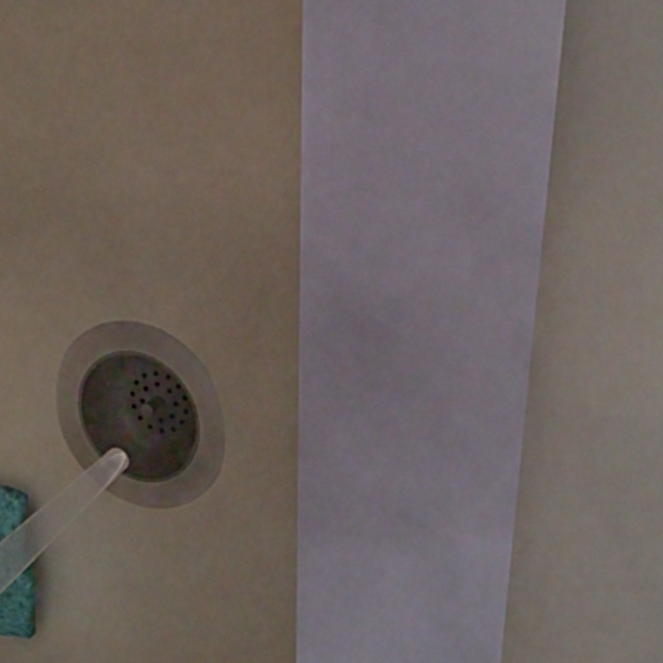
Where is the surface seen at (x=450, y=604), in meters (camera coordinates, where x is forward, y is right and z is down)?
(0.100, 0.016, 0.037)

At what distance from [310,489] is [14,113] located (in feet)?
0.979

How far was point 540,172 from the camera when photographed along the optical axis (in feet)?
0.268

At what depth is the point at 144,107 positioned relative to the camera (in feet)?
1.008

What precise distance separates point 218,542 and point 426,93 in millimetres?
320

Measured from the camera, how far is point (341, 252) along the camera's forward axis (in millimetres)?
89

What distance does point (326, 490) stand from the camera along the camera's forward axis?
9.9 cm

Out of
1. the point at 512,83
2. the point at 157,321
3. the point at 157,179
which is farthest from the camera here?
the point at 157,321

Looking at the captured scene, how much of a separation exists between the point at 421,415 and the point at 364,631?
0.034m

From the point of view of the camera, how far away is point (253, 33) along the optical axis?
283mm

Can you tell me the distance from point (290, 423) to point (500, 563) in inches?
9.33

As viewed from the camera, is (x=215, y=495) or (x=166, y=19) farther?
(x=215, y=495)

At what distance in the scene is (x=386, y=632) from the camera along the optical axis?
103 mm

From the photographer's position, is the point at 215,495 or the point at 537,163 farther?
the point at 215,495

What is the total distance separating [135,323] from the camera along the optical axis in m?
0.344

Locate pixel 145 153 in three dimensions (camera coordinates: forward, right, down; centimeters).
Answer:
(31.4, -8.3, -7.9)

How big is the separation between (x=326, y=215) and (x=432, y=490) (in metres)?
0.038

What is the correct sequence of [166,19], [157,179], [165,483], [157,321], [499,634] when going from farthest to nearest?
1. [165,483]
2. [157,321]
3. [157,179]
4. [166,19]
5. [499,634]

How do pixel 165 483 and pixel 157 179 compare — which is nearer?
pixel 157 179

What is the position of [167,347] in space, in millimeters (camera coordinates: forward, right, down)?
(341, -78, 7)

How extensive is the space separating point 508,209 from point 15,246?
1.060ft

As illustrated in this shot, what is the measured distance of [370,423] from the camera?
0.311 ft

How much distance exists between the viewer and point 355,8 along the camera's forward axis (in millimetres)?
81
